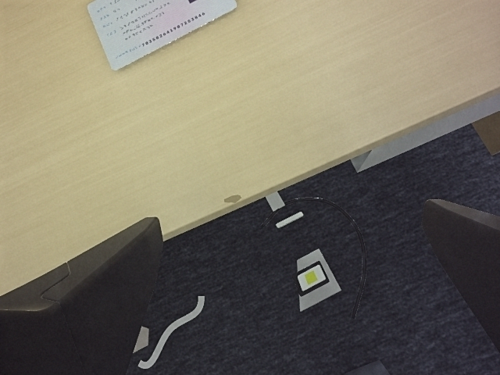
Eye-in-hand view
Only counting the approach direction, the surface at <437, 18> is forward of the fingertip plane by 4 inches.
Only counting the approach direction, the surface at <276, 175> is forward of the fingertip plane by 3 inches.
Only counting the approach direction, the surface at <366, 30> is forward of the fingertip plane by 4 inches.
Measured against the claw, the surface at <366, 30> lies right.
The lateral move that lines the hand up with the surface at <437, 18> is 4 inches to the right.
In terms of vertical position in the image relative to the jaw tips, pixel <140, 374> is further down.
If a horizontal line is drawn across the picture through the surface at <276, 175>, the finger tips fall below it.
